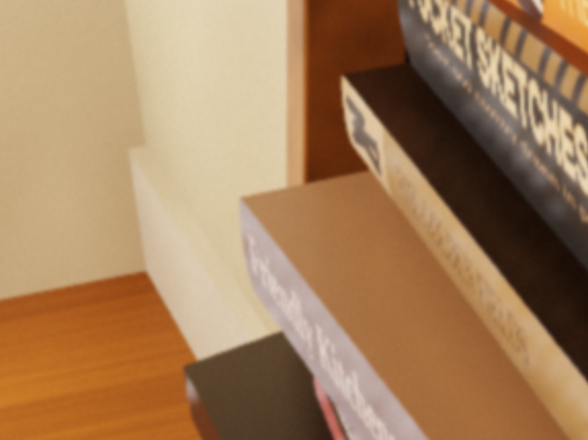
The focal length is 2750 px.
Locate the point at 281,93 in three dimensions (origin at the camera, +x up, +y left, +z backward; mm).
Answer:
(70, 7, -1517)

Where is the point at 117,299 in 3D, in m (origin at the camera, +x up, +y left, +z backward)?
(-0.060, 0.133, -2.076)

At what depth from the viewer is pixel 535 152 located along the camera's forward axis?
0.422 meters

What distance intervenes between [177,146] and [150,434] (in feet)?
0.731

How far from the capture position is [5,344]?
201.8 centimetres

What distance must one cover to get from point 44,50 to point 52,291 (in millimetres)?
190

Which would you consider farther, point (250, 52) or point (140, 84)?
point (140, 84)

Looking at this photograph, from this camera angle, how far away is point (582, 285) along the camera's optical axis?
40.0 centimetres

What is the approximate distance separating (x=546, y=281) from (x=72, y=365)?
1576mm

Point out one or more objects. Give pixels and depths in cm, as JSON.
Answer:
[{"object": "book", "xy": [394, 127], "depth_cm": 49.0}]

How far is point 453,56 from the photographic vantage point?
47.5 cm

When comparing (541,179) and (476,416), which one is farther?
(541,179)

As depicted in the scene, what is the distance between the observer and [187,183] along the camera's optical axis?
1926 millimetres

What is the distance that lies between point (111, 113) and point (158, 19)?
18.8cm

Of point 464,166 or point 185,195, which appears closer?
point 464,166

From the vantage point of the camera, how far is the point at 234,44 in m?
1.633

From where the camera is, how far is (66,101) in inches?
81.54

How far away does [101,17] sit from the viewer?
6.750 ft
